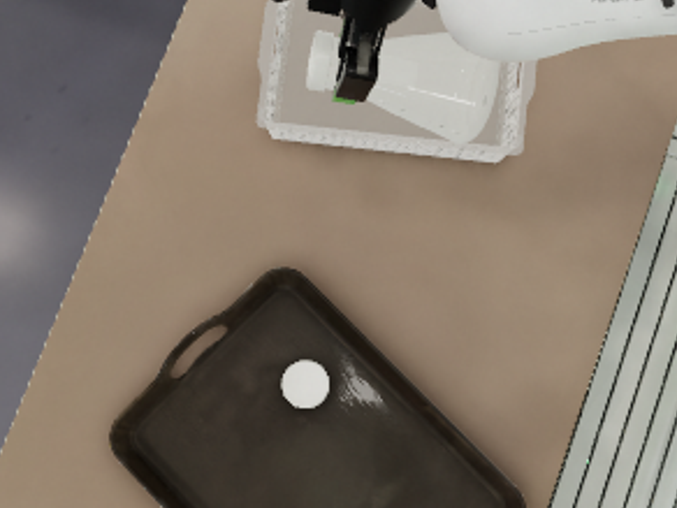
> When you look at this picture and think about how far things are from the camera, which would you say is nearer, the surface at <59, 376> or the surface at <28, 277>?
It looks like the surface at <59, 376> is nearer.
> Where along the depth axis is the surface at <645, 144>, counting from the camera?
Looks like 97.9 cm.
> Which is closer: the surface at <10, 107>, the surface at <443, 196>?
That would be the surface at <443, 196>.
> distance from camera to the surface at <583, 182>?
It's about 97.1 cm away.
